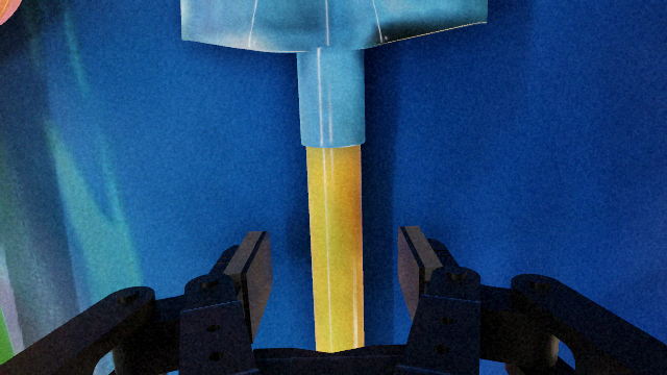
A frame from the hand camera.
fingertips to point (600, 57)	Right by 9.7cm, up by 6.9cm, forward by 2.4cm
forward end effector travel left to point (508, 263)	2.1cm
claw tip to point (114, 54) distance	10.5cm
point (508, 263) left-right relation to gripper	Right
